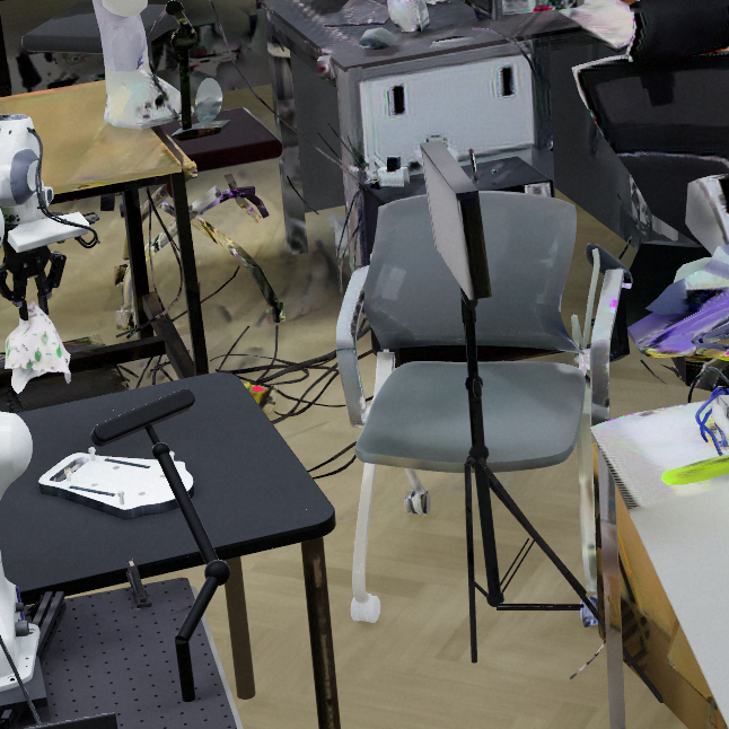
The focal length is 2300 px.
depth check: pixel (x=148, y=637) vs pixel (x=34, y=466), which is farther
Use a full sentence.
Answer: Of pixel (x=148, y=637) and pixel (x=34, y=466), the more remote from the camera is pixel (x=34, y=466).
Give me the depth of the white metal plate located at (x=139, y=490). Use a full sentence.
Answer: Seen from the camera, the white metal plate located at (x=139, y=490) lies at a depth of 4.00m.
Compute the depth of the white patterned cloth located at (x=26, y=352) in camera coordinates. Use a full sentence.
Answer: The distance between the lens and the white patterned cloth located at (x=26, y=352) is 3.89m.
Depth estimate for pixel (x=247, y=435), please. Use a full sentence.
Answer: The depth at pixel (x=247, y=435) is 4.22m.
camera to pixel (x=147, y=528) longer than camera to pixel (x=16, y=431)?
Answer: Yep.
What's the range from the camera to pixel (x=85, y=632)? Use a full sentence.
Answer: The camera sees pixel (x=85, y=632) at a depth of 3.61m.
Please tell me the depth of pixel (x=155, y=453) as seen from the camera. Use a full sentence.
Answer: The z-distance from the camera to pixel (x=155, y=453) is 3.51m.
